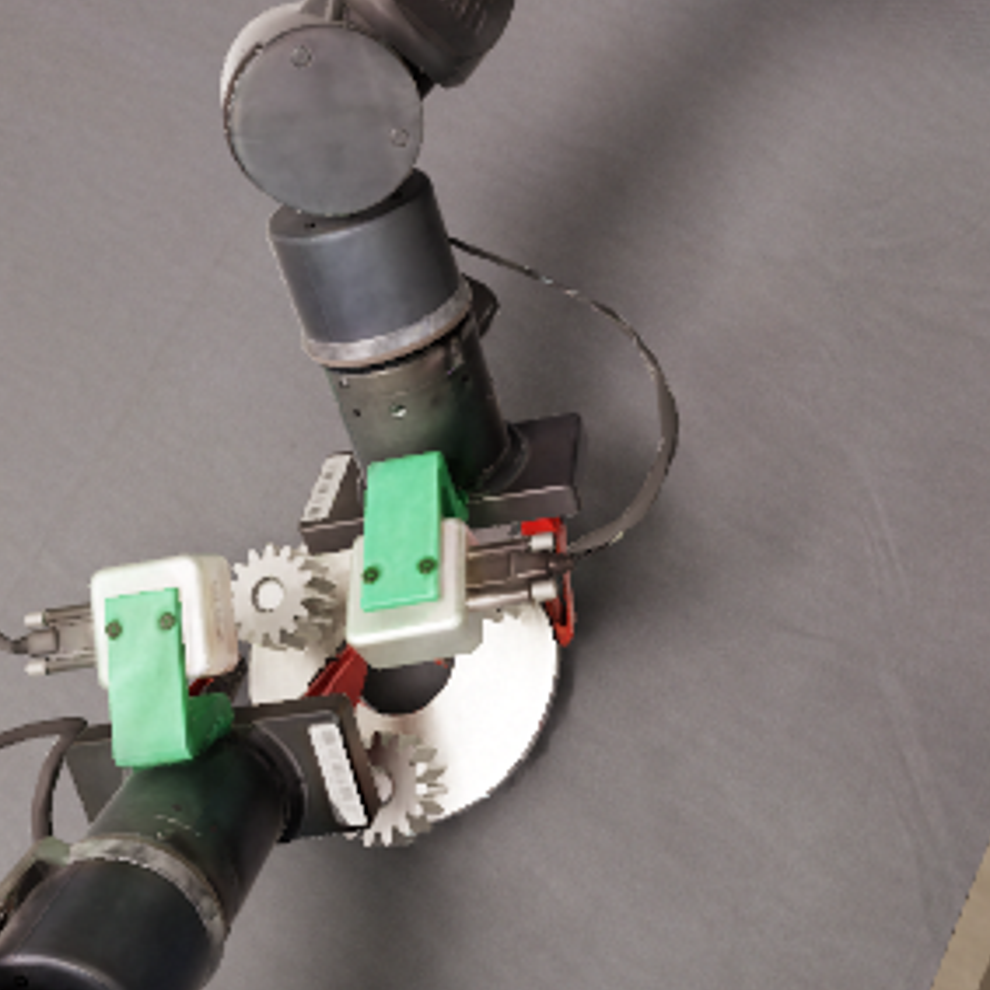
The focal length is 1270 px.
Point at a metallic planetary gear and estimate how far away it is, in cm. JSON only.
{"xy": [393, 757], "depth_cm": 49.8}
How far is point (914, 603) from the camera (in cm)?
52.7
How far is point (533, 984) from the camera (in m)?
0.50
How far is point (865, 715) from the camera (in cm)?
51.5
